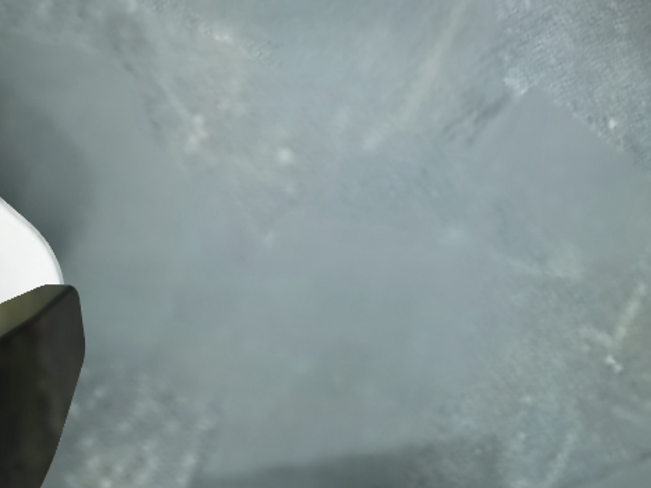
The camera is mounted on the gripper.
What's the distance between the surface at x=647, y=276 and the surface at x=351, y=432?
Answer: 8.3 cm
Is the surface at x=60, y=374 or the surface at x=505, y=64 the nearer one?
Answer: The surface at x=60, y=374
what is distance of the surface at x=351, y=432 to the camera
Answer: 21.0 cm
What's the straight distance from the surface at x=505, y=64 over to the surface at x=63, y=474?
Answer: 14.1 cm
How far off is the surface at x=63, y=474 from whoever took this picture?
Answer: 20.2 cm
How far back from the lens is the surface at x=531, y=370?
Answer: 21.4 cm
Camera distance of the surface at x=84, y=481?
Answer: 20.3 cm
